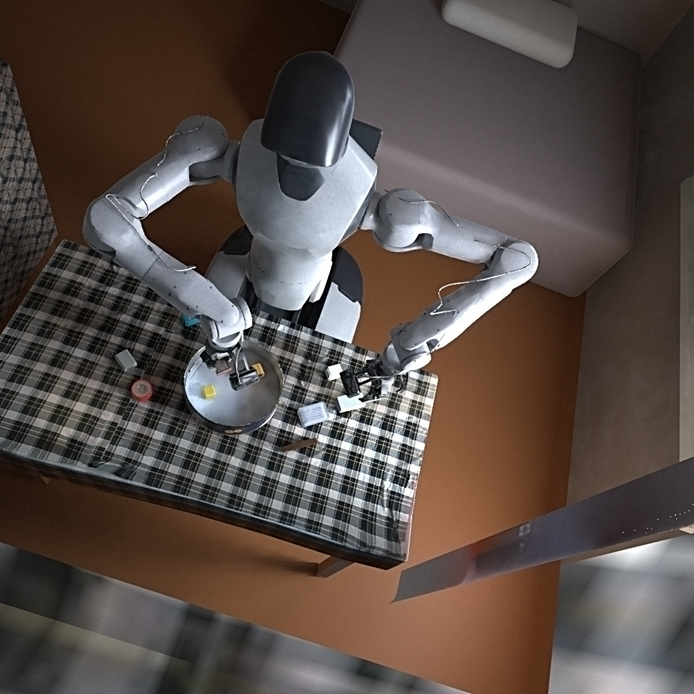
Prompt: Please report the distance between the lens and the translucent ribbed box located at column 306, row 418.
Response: Somewhere near 1.71 meters.

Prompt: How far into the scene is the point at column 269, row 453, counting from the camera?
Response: 1.67 meters, roughly.

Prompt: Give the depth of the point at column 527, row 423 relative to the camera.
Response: Somewhere near 2.79 meters.

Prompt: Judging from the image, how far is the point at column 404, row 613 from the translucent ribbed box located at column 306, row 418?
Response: Just about 1.04 meters.

